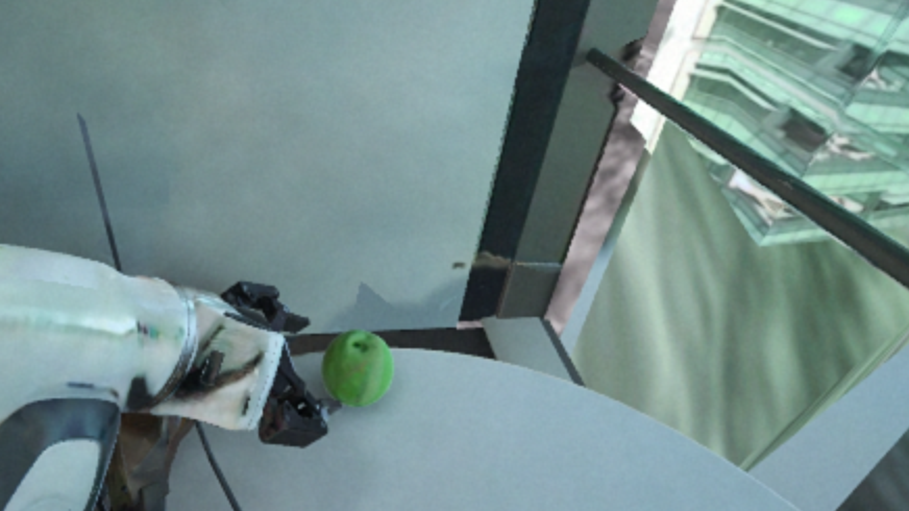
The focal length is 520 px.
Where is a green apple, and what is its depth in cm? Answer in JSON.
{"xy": [353, 368], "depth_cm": 54.6}
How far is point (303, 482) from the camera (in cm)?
50.8
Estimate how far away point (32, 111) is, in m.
1.127
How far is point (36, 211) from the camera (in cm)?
126.1
